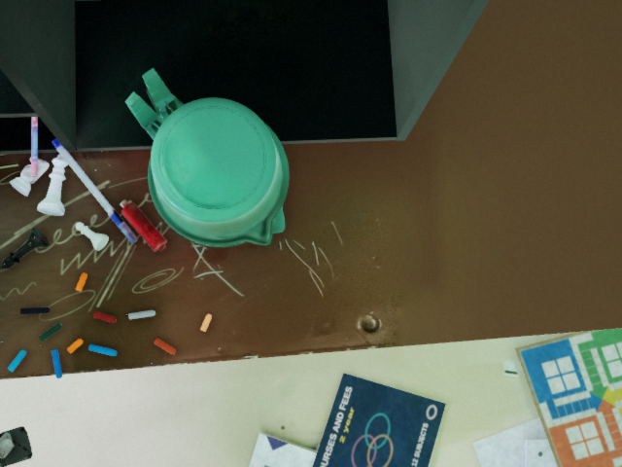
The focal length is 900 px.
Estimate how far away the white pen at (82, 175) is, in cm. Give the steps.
Real size ~ 11.1 cm
Edges: (53, 140), (118, 220)
Size in the image = sqrt((118 - 53)**2 + (220 - 140)**2) = 103 px
Depth = focal length * real size / size in the image = 900 * 11.1 / 103 = 97.0 cm
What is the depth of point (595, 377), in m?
1.994
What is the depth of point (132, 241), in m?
0.963
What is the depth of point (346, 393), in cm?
198.7
